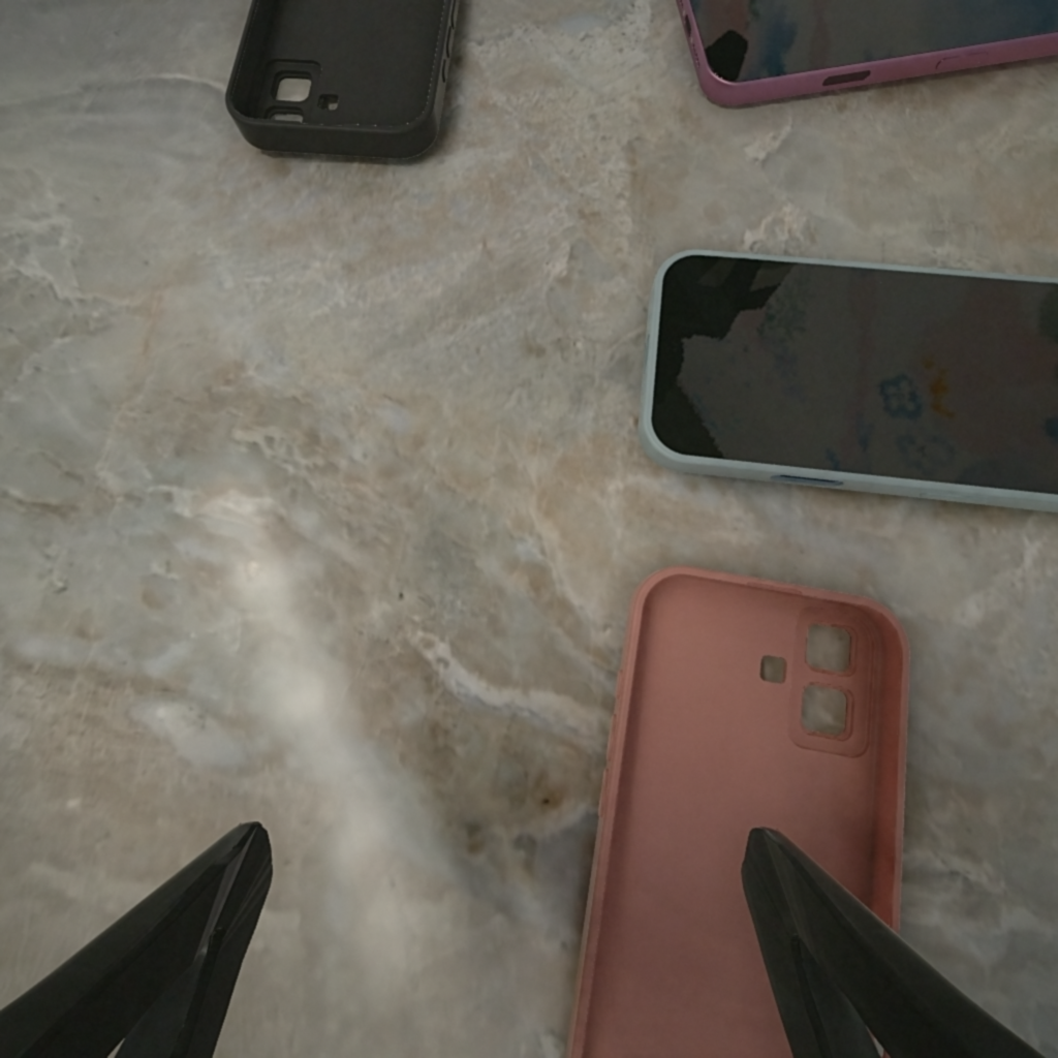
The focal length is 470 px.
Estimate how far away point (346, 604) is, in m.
0.14
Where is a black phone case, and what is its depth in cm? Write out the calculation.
Location: (389, 101)
Edges: (232, 68), (446, 80)
Size in pixels = sqrt((446 - 232)^2 + (80 - 68)^2) = 214 px
Actual size: about 7.7 cm
Distance = focal length * actual size / size in pixels = 470 * 7.7 / 214 = 16.9 cm
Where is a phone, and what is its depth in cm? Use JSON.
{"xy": [819, 337], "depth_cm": 14.7}
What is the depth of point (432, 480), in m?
0.15
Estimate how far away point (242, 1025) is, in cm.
12.4
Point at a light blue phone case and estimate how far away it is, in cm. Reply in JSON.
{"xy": [982, 496], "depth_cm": 13.7}
